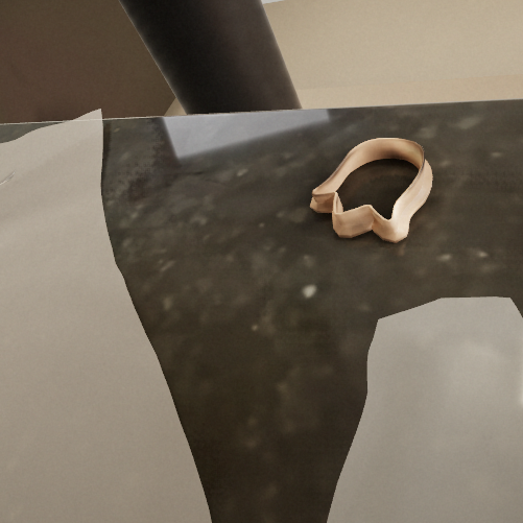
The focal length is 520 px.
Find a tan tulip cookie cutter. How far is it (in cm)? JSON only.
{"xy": [371, 151], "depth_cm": 23.9}
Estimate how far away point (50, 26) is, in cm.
148.0
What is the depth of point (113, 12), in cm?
167.1
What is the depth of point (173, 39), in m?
0.492
